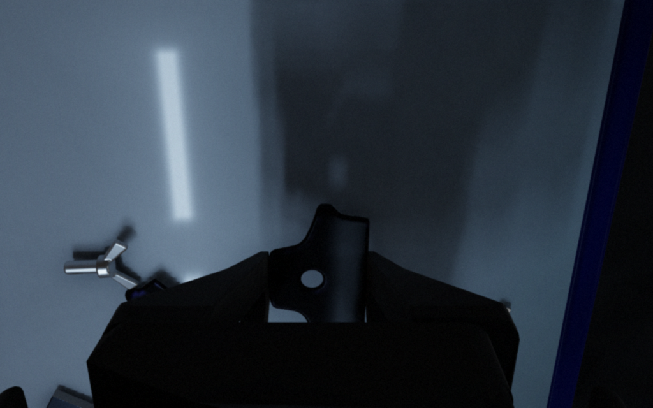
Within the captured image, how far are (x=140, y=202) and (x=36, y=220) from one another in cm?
3.9

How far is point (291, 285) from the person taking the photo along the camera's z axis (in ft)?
0.60

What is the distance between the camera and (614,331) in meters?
0.88

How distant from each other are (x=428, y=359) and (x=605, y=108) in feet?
0.44

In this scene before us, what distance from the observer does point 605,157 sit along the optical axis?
0.20 meters

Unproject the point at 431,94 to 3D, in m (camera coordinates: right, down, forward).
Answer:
(0.034, -0.036, 0.190)

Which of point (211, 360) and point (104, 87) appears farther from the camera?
point (104, 87)

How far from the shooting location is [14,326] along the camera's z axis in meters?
0.23

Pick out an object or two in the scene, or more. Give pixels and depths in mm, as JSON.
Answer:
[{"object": "silver wing screw", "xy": [105, 269], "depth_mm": 206}, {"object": "black cap", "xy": [340, 248], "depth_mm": 177}]

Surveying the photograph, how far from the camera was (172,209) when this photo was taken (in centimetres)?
20.6

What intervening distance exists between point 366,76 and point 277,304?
0.08m

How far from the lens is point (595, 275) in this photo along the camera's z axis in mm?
220

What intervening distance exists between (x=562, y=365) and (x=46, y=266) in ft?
0.67

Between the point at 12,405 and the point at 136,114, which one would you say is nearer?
the point at 12,405

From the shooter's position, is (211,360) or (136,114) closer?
(211,360)

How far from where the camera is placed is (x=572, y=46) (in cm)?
18.4

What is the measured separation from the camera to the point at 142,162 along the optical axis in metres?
0.20

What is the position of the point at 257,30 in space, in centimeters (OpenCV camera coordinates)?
(-2.1, -5.4, 18.1)
